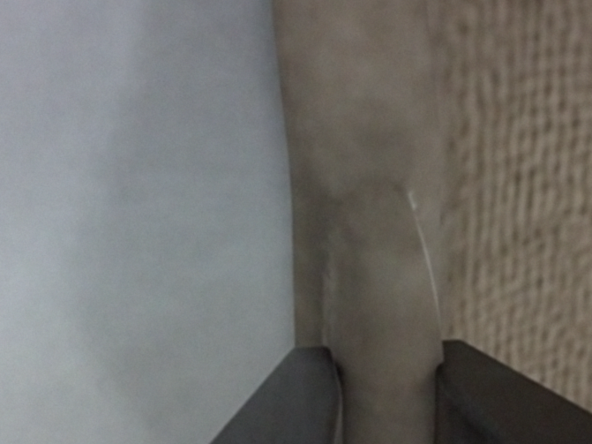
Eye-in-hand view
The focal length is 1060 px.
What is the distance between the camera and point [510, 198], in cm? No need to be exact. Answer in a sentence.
The range from the camera to point [510, 198] is 12 cm.
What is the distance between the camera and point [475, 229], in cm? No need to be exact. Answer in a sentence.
The range from the camera to point [475, 229] is 12 cm.
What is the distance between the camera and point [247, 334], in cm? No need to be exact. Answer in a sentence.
The range from the camera to point [247, 334] is 14 cm.
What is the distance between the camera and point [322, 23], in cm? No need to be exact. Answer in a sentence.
The range from the camera to point [322, 23] is 11 cm.
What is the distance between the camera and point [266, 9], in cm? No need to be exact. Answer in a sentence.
The range from the camera to point [266, 9] is 12 cm.
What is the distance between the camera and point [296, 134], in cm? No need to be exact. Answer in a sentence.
The range from the camera to point [296, 134] is 11 cm.
